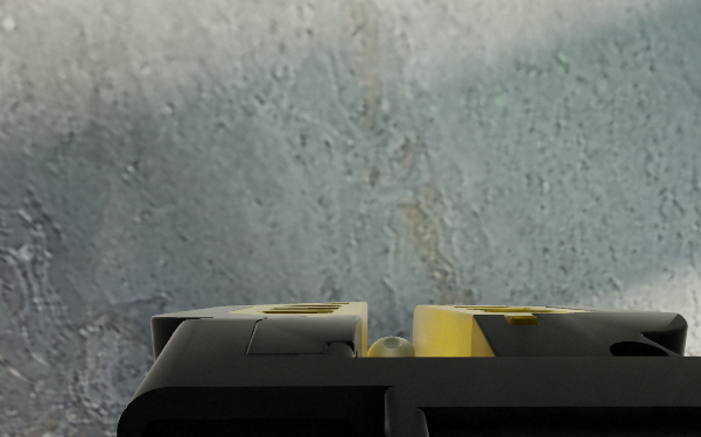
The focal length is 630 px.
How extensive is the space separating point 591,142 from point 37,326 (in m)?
0.148

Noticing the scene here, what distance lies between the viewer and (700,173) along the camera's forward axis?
0.532 ft

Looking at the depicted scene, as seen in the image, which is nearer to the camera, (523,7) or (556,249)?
(523,7)

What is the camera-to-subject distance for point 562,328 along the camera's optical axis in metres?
0.073

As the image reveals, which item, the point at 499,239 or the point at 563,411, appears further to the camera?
the point at 499,239

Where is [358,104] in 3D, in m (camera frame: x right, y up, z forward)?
(0.002, 0.027, 0.150)

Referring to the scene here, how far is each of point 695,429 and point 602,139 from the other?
0.121 metres

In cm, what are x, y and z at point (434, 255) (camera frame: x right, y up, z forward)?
(2.2, -1.0, 16.4)

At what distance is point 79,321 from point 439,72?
11.0cm

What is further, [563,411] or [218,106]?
[218,106]

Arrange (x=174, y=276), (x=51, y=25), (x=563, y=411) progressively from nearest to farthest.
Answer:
1. (x=563, y=411)
2. (x=51, y=25)
3. (x=174, y=276)

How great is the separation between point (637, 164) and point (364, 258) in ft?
0.241

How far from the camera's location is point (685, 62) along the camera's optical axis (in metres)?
0.153

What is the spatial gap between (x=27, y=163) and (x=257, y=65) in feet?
0.193

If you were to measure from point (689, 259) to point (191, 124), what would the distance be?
13.5 cm

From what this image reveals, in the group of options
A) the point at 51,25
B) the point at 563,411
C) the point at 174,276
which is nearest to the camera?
the point at 563,411

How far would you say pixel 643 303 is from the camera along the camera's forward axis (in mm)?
173

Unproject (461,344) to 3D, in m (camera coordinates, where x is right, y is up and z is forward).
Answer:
(0.015, -0.017, 0.086)

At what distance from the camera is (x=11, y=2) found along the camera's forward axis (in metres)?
0.138

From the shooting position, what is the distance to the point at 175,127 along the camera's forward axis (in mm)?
149

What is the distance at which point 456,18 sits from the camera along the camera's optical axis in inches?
5.74

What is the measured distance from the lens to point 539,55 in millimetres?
150

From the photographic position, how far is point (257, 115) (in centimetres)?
15.0
